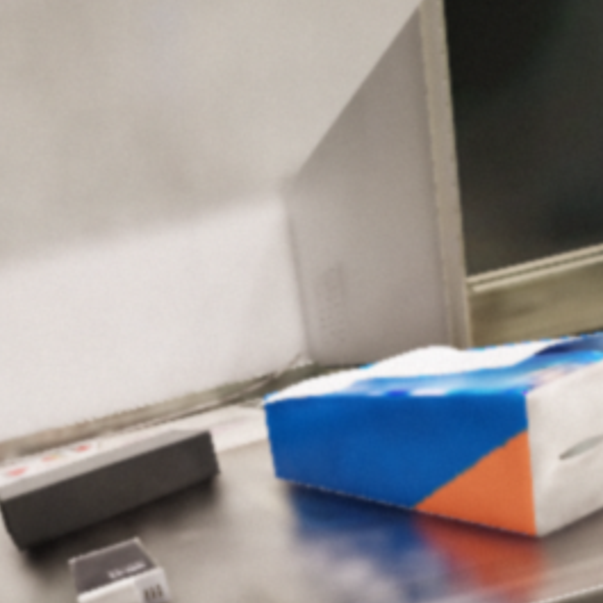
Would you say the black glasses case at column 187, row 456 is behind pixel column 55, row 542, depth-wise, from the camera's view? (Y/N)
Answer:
Y
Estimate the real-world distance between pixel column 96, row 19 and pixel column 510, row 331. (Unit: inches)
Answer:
26.3 inches
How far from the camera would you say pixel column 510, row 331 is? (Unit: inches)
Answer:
17.3 inches
